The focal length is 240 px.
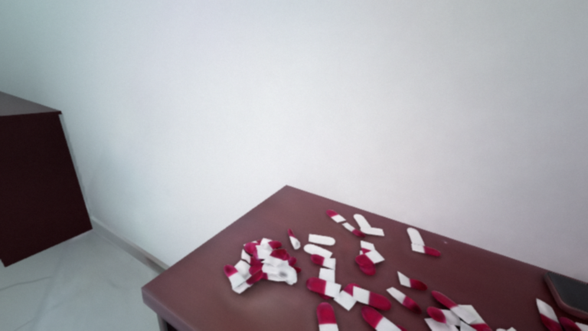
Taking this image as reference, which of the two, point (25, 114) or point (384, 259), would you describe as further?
point (25, 114)

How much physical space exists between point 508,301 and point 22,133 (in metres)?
1.854

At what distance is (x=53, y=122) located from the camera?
4.019 feet

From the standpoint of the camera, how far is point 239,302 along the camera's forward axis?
0.321m

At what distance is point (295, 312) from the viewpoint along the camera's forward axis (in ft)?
1.032

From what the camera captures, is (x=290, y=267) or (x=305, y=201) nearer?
(x=290, y=267)

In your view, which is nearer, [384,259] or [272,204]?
[384,259]

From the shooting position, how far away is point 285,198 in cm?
58.9

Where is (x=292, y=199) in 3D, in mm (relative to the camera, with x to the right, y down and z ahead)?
(-5, 85, 585)

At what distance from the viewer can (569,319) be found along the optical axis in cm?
33.7

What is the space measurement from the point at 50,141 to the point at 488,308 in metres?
1.828

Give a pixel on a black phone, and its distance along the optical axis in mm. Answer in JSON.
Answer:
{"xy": [569, 291], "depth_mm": 367}

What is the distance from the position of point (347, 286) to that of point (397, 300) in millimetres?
74

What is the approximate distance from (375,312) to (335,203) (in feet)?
0.936

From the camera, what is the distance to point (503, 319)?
1.080 feet

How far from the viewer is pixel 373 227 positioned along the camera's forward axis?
0.492m

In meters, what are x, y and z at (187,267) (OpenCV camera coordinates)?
(-0.166, 0.160, 0.368)

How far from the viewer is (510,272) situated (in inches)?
16.27
